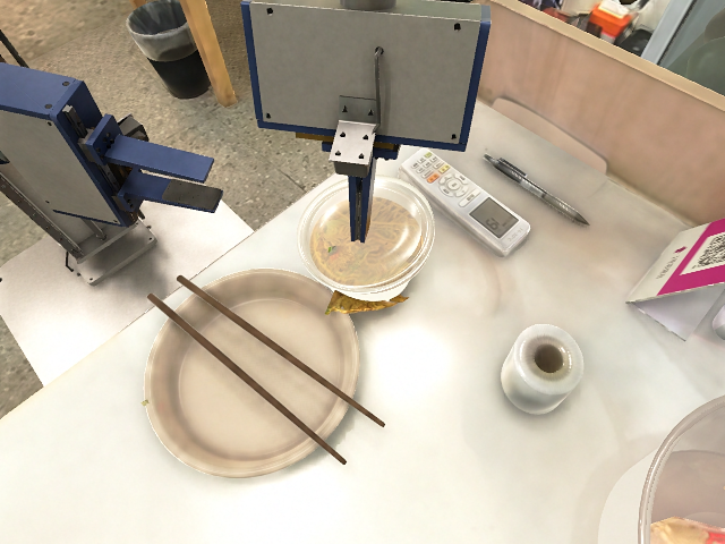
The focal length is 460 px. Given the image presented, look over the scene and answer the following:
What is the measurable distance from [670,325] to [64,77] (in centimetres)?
58.0

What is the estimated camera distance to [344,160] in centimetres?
30.7

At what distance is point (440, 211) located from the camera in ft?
1.70

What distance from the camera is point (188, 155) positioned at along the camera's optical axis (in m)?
0.41

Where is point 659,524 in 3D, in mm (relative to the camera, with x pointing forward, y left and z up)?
(327, -213, -180)

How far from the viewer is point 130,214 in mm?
475

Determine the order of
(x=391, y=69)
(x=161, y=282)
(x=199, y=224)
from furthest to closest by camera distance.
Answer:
1. (x=199, y=224)
2. (x=161, y=282)
3. (x=391, y=69)

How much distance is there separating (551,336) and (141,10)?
1904mm

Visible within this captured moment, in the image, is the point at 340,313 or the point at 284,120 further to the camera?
the point at 340,313

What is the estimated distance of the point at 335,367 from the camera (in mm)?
433

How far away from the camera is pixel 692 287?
15.24 inches

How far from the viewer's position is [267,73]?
31.1 cm

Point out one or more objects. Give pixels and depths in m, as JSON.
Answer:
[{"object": "purple qr code stand", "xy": [679, 281], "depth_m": 0.411}, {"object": "white air conditioner remote", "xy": [458, 203], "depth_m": 0.502}, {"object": "dark brown chopstick", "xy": [165, 308], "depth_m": 0.433}]

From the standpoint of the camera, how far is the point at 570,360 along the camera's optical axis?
378mm

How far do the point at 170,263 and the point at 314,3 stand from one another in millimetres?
854

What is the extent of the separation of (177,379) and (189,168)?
0.644 feet

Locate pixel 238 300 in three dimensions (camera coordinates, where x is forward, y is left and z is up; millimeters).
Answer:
(471, 128, -30)

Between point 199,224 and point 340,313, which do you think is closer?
point 340,313
